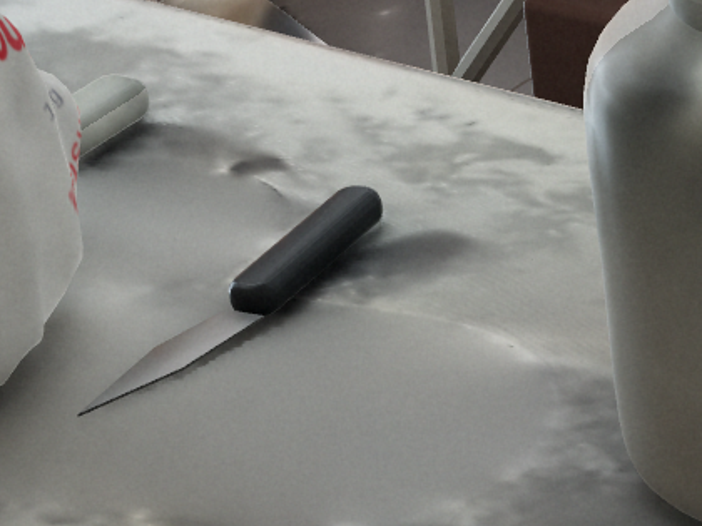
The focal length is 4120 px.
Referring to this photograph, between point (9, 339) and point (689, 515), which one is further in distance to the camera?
point (9, 339)

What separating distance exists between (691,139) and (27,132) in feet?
1.069

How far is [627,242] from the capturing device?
1.311 metres

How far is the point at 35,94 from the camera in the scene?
1521 millimetres

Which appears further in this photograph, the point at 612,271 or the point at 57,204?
the point at 57,204

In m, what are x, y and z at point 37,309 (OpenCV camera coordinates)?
(-0.114, 0.017, 1.495)

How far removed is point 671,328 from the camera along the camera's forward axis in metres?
1.309

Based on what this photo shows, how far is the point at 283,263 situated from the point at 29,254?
0.100 meters

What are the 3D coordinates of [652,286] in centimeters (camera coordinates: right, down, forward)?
(9.6, 0.7, 130.8)

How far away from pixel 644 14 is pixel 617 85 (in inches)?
1.26

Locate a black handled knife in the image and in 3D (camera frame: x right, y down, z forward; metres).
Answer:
[345,226], at (-0.002, -0.014, 1.553)

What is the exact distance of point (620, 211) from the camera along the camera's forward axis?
51.47 inches

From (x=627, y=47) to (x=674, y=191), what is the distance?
0.180 feet

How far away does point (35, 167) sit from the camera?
4.938ft

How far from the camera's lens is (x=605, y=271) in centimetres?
134.2

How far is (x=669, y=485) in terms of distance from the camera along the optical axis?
134.5 centimetres

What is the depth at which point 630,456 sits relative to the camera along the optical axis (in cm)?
137.1

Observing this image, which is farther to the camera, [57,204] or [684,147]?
[57,204]
